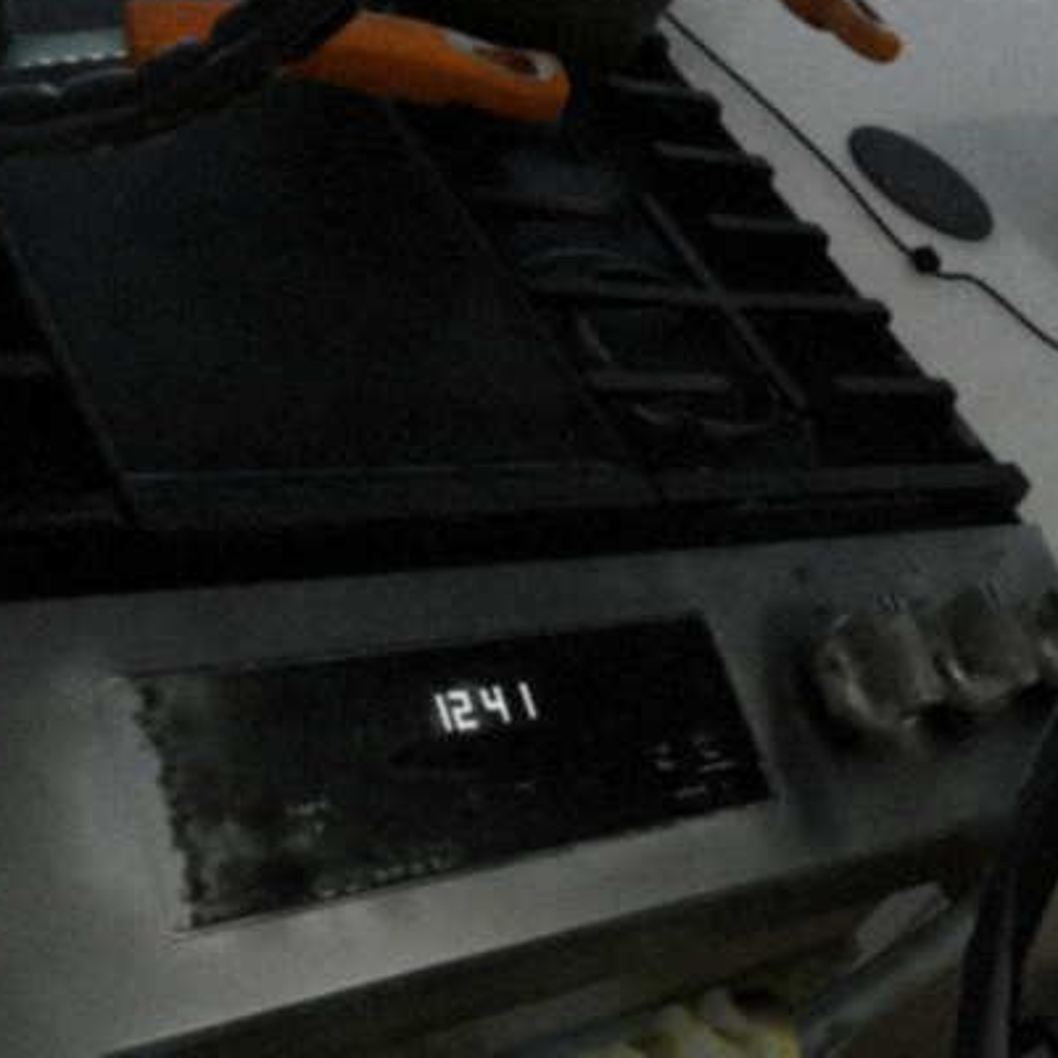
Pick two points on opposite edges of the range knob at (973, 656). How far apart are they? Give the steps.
Actual size ≈ 5.1 cm
Edges: (947, 599), (998, 709)
Apparent size = √((998 − 947)² + (709 − 599)²) = 121 px
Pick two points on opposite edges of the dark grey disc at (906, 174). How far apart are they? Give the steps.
Actual size ≈ 11.2 cm
Edges: (849, 136), (992, 230)
Apparent size = √((992 − 849)² + (230 − 136)²) = 171 px
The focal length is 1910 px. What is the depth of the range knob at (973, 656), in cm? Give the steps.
Depth = focal length × actual size ÷ apparent size = 1910 × 5.1 ÷ 121 = 80.5 cm
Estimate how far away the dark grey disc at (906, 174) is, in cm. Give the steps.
Depth = focal length × actual size ÷ apparent size = 1910 × 11.2 ÷ 171 = 125.1 cm
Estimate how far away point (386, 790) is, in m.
0.609
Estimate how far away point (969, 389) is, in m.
1.057
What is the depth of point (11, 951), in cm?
50.3
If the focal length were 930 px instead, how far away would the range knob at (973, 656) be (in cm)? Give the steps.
Depth = focal length × actual size ÷ apparent size = 930 × 5.1 ÷ 121 = 39.2 cm
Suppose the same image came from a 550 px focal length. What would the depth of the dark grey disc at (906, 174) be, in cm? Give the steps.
Depth = focal length × actual size ÷ apparent size = 550 × 11.2 ÷ 171 = 36.0 cm
